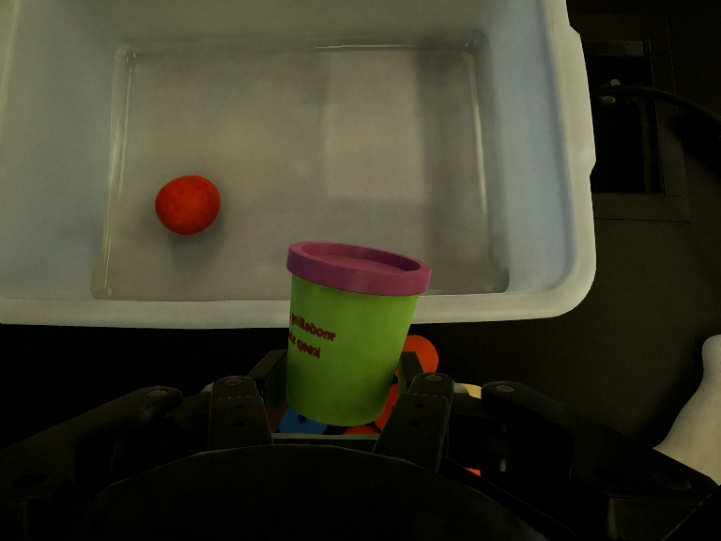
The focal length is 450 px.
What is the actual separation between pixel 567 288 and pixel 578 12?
0.29 metres

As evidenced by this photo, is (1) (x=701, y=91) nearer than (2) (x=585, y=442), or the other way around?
(2) (x=585, y=442)

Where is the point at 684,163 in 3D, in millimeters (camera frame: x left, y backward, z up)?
(-266, -373, 87)

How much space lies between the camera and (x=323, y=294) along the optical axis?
0.14m

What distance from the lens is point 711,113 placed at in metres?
0.32

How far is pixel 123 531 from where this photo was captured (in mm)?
32

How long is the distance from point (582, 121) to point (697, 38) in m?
0.24

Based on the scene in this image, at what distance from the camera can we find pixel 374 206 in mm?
360

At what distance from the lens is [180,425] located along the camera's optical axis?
120mm

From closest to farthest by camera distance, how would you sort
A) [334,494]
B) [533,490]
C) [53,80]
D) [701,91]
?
1. [334,494]
2. [533,490]
3. [53,80]
4. [701,91]

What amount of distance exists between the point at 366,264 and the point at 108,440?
0.10 m

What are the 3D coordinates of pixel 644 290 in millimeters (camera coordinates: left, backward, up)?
(-220, -352, -16)

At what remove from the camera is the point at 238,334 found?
1.139ft

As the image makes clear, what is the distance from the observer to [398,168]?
36.6 cm

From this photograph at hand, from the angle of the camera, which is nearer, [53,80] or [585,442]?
[585,442]

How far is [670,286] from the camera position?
35.3 centimetres
